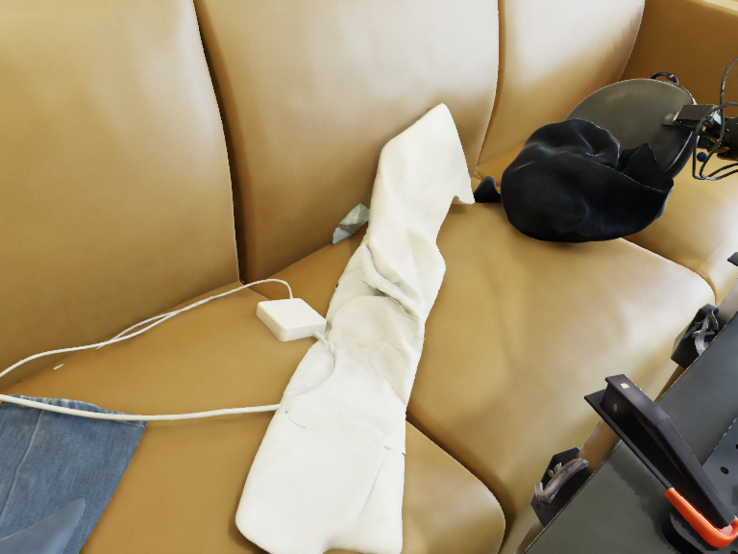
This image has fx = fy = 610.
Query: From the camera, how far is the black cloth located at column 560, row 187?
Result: 98.5 cm
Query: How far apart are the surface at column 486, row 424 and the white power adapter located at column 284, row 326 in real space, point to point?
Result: 28.8 cm
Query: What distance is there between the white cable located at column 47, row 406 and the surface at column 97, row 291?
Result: 15.9 cm
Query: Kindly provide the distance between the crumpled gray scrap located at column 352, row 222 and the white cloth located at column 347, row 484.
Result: 49.3 cm
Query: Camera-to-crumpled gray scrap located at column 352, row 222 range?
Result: 101.1 cm
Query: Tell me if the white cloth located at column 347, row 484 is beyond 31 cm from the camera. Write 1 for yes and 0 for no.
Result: 1
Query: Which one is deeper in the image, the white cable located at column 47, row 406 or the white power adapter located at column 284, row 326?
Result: the white power adapter
